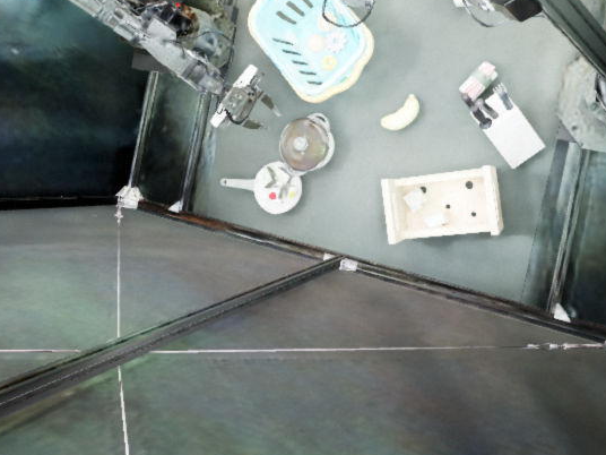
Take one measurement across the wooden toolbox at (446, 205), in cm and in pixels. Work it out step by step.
Physical span ~ 21.2 cm
Endpoints: (385, 213), (499, 199)
Span in pixels = sqrt((499 - 385)**2 + (213 - 199)**2) = 115 px
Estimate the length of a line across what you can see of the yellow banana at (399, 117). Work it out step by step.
Physical span ~ 8.6 cm
Endpoints: (386, 128), (418, 102)
Span in pixels = sqrt((418 - 386)**2 + (128 - 102)**2) = 41 px
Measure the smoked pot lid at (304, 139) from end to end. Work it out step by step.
Physical span ~ 11.7 cm
Endpoints: (304, 117), (304, 172)
Span in pixels = 172 - 117 = 55 px
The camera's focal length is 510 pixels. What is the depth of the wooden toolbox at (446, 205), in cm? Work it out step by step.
Depth = focal length * physical span / span in pixels = 510 * 21.2 / 115 = 94.0 cm
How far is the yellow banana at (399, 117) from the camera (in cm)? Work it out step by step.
Depth = focal length * physical span / span in pixels = 510 * 8.6 / 41 = 107.0 cm
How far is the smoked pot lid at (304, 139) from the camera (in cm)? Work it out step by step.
Depth = focal length * physical span / span in pixels = 510 * 11.7 / 55 = 108.5 cm
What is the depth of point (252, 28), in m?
1.085
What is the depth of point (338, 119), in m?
1.149
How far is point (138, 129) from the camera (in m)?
1.313
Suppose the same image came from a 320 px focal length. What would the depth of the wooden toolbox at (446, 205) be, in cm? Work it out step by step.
Depth = focal length * physical span / span in pixels = 320 * 21.2 / 115 = 59.0 cm
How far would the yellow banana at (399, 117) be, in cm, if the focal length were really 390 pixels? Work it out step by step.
Depth = focal length * physical span / span in pixels = 390 * 8.6 / 41 = 81.8 cm
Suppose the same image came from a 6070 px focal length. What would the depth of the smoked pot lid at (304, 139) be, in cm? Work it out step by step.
Depth = focal length * physical span / span in pixels = 6070 * 11.7 / 55 = 1291.3 cm
